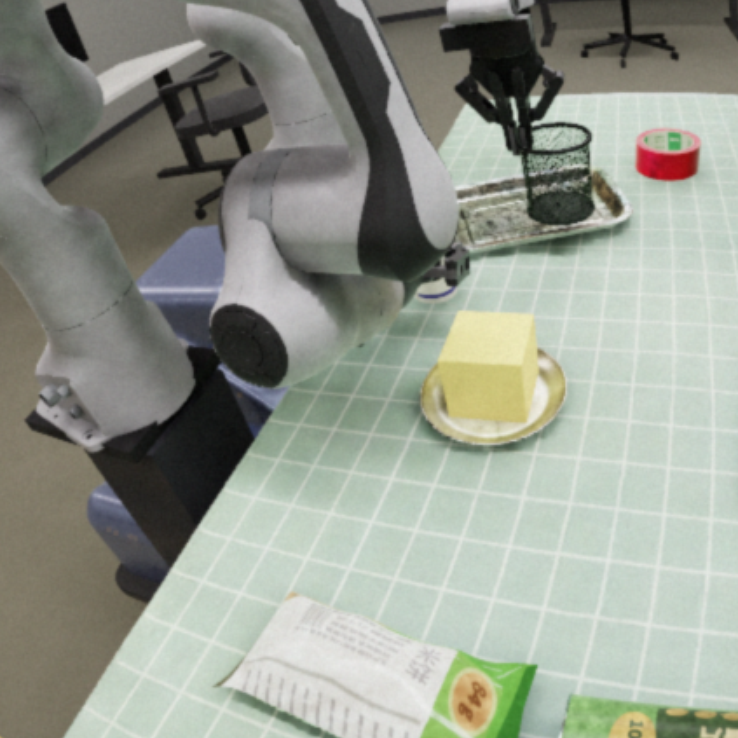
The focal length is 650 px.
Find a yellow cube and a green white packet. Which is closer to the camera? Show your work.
Yellow cube: at (501, 379), depth ≈ 52.3 cm
Green white packet: at (403, 698), depth ≈ 35.0 cm
Comparison: 35.0 < 52.3
Answer: green white packet
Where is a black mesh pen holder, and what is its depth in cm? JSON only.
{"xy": [583, 206], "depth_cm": 70.3}
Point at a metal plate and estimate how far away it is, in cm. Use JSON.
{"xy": [433, 409], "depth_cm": 59.2}
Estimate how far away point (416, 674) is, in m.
0.359
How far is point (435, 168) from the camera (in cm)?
40.7
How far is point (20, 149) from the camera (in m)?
0.514
